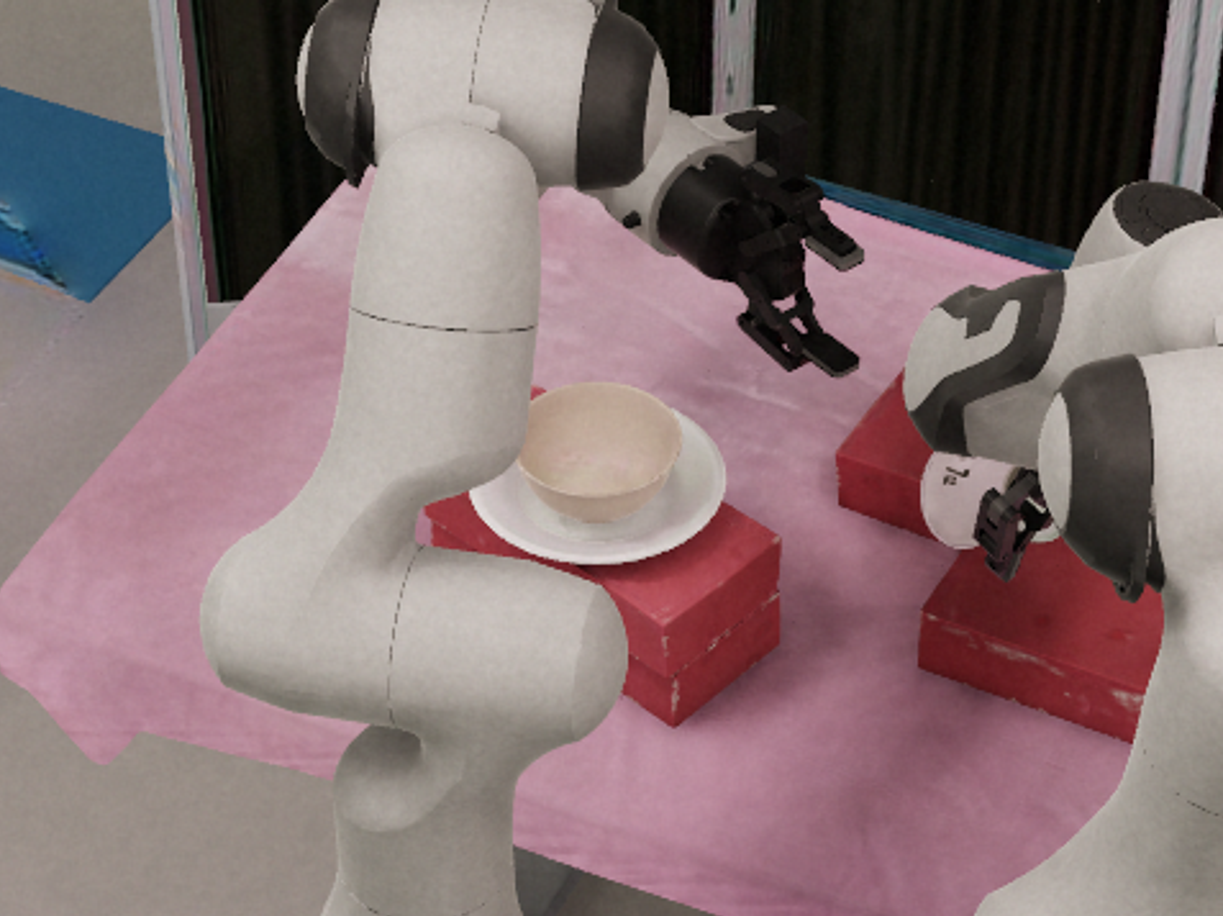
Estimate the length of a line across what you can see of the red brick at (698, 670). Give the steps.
Physical size ≈ 11.9 cm
Edges: (631, 700), (779, 636)
Size in pixels = √((779 − 631)² + (700 − 636)²) = 161 px
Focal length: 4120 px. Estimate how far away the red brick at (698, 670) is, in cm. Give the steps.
Distance = focal length × physical size ÷ size in pixels = 4120 × 11.9 ÷ 161 = 304.5 cm
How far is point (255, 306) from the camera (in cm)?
319.2
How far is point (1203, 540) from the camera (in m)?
2.01
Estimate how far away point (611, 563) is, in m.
2.79
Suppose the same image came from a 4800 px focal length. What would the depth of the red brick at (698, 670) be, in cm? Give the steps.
Distance = focal length × physical size ÷ size in pixels = 4800 × 11.9 ÷ 161 = 354.8 cm
